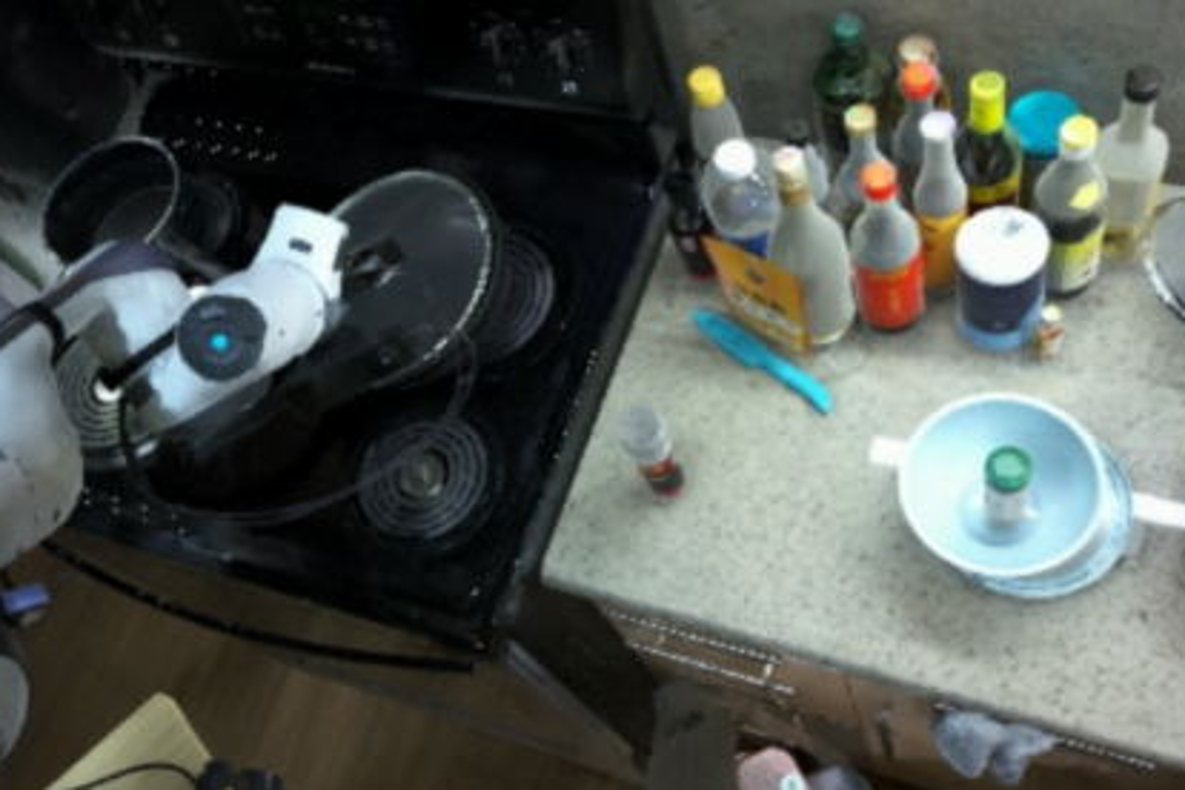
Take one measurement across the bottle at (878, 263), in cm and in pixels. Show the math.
Actual size ≈ 6.6 cm
Opposite edges: (853, 265), (921, 262)
Size in pixels = √((921 − 853)² + (265 − 262)²) = 68 px
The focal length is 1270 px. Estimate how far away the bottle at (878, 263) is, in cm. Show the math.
Distance from the camera = focal length × actual size ÷ size in pixels = 1270 × 6.6 ÷ 68 = 123.3 cm
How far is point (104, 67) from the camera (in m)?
1.784
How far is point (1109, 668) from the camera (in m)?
1.164
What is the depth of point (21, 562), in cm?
261.8
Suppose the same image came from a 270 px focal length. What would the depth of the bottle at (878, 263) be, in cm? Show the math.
Distance from the camera = focal length × actual size ÷ size in pixels = 270 × 6.6 ÷ 68 = 26.2 cm
